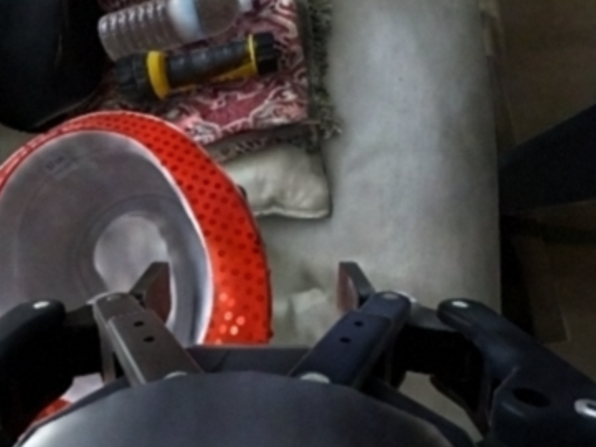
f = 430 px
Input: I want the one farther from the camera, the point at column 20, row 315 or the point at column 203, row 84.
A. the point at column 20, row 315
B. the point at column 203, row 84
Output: B. the point at column 203, row 84
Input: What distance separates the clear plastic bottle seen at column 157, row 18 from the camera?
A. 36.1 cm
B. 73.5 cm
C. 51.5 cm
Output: C. 51.5 cm
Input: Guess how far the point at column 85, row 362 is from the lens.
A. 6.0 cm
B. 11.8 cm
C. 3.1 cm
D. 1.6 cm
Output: B. 11.8 cm
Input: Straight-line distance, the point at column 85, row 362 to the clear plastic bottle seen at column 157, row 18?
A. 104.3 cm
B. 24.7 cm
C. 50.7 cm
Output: C. 50.7 cm
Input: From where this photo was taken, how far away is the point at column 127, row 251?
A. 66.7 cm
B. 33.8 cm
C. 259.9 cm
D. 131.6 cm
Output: B. 33.8 cm
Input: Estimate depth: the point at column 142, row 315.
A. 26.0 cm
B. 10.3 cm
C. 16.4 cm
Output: B. 10.3 cm
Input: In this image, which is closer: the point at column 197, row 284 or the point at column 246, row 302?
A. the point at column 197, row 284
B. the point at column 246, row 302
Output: B. the point at column 246, row 302
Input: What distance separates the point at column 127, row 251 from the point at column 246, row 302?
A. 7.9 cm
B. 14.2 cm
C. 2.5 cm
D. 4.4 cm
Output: B. 14.2 cm
